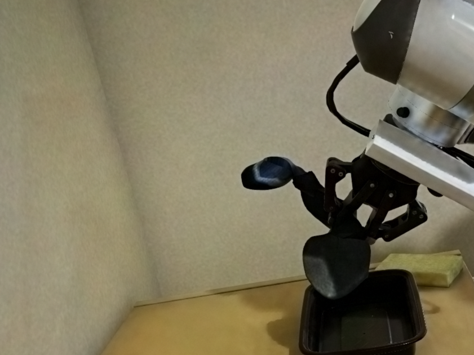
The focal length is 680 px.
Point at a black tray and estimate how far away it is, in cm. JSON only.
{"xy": [344, 325], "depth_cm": 90.5}
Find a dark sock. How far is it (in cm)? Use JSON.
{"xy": [347, 250], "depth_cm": 76.8}
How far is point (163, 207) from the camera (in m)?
1.197
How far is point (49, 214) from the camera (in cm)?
89.3
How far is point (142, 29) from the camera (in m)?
1.091
